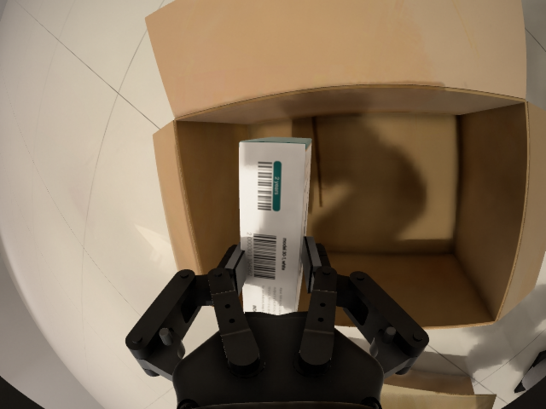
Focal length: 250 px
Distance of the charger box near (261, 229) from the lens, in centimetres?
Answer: 15 cm
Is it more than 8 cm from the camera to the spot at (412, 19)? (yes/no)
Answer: yes
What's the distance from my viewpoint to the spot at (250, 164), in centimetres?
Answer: 14 cm
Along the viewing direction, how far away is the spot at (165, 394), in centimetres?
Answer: 87 cm
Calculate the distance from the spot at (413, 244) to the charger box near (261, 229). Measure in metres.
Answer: 0.32 m
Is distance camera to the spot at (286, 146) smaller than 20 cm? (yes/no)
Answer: yes
